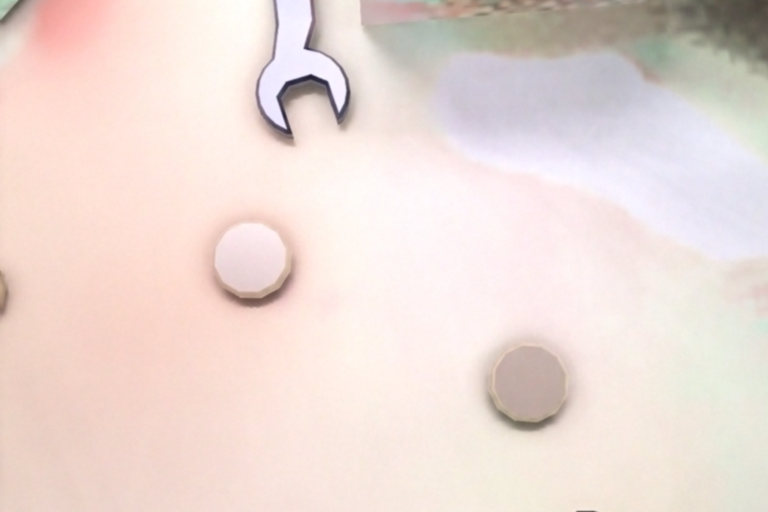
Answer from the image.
Side to side, the width of the light grey button at <527, 385> is about 16mm.
From the lens, the light grey button at <527, 385> is about 163mm away.
